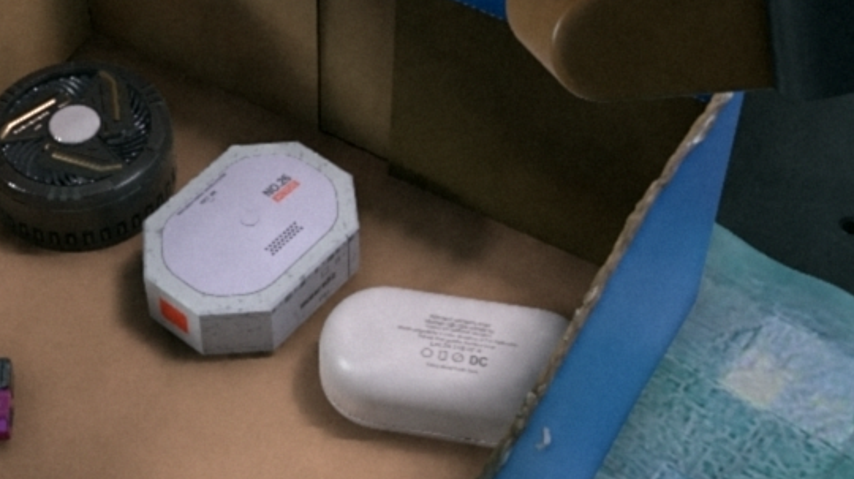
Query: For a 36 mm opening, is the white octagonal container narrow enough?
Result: No
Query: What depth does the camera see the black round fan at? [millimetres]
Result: 534 mm
